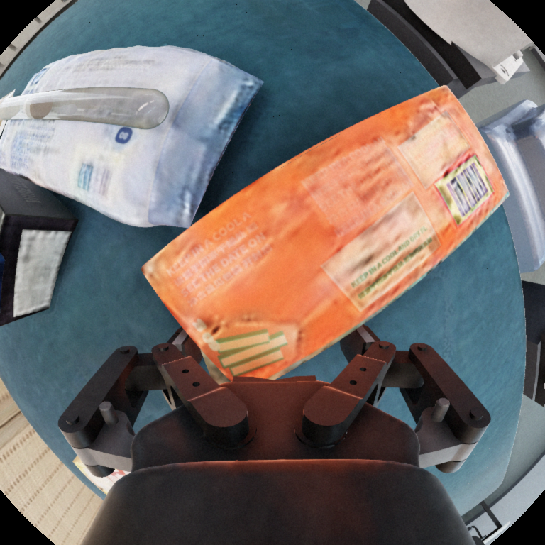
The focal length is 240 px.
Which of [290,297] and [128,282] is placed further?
[128,282]

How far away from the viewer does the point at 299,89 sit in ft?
0.47

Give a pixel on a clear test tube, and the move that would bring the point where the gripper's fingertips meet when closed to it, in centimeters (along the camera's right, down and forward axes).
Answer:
[80,103], offset (-9.6, -12.0, -8.0)

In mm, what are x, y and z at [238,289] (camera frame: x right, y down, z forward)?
(-15, 8, 108)

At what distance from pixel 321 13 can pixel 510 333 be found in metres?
0.39

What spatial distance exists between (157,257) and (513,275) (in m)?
0.32

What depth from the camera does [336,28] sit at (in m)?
0.13

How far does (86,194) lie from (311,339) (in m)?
0.15

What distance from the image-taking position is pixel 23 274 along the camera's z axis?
0.369 ft

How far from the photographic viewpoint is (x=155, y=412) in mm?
174

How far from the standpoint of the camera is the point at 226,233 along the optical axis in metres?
0.10

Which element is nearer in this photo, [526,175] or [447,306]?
[447,306]

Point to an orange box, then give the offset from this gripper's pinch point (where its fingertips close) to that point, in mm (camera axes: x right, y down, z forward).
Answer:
(250, 284), offset (-11, -31, -42)

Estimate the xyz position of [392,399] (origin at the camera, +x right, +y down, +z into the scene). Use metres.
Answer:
(0.107, 0.113, 0.174)

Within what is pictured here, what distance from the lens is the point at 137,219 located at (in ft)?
0.38

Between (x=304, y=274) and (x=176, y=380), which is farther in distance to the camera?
(x=304, y=274)

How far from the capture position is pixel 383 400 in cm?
17.4

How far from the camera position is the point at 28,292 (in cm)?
12.4

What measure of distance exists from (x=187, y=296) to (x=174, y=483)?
94 mm
